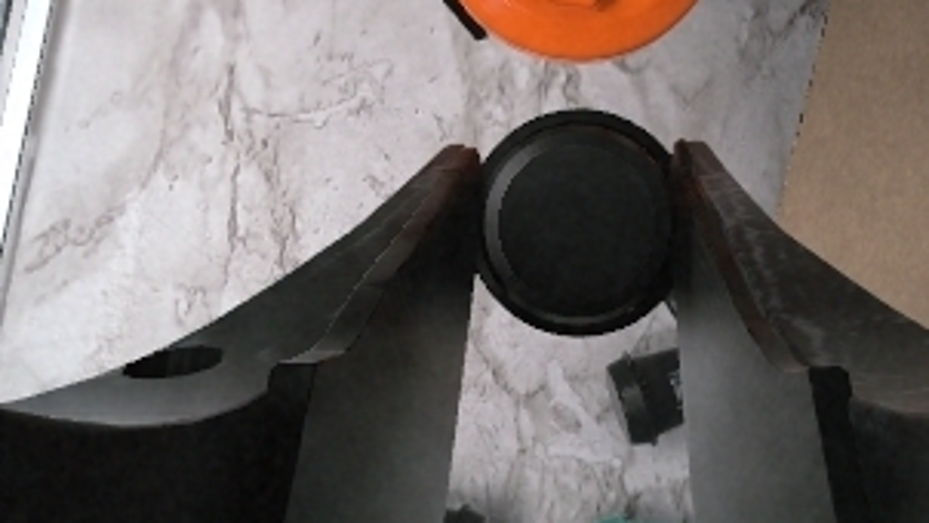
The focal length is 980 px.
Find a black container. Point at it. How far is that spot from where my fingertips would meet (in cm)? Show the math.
Where the fingertips would meet: at (577, 132), depth ≈ 14.4 cm
Black container: at (542, 210), depth ≈ 12.3 cm
Forward = object depth - fingertip depth = 12.3 - 14.4 = -2.1 cm
Right of the fingertips ≈ -0.4 cm
Down from the fingertips ≈ 1.0 cm
Total distance = √(forward² + right² + down²) = √((-2.1)² + (-0.4)² + 1.0²) = 2.4 cm
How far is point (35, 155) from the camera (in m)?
0.392
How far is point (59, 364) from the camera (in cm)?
38.6
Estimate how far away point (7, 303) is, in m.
0.388
